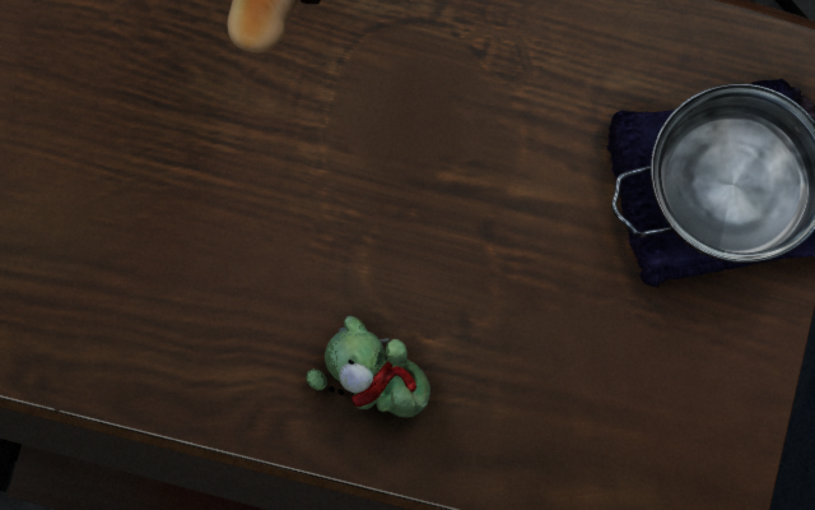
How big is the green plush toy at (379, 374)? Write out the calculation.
True size ≈ 6.1 cm
Edges: (344, 327), (410, 416)
Apparent size = √((410 − 344)² + (416 − 327)²) = 111 px
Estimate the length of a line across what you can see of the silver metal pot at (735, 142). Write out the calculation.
True size ≈ 9.6 cm
Edges: (713, 86), (713, 258)
Apparent size = 258 − 86 = 172 px
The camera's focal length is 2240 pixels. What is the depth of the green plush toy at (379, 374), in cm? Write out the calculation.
Distance = focal length × true size ÷ apparent size = 2240 × 6.1 ÷ 111 = 123.1 cm
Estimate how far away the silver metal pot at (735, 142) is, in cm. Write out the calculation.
Distance = focal length × true size ÷ apparent size = 2240 × 9.6 ÷ 172 = 125.0 cm
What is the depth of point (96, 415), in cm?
124.0
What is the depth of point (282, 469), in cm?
105.2
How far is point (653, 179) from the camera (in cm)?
121.8
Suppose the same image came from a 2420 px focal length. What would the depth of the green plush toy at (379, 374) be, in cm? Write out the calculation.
Distance = focal length × true size ÷ apparent size = 2420 × 6.1 ÷ 111 = 133.0 cm
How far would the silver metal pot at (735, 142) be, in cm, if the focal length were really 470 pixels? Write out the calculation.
Distance = focal length × true size ÷ apparent size = 470 × 9.6 ÷ 172 = 26.2 cm
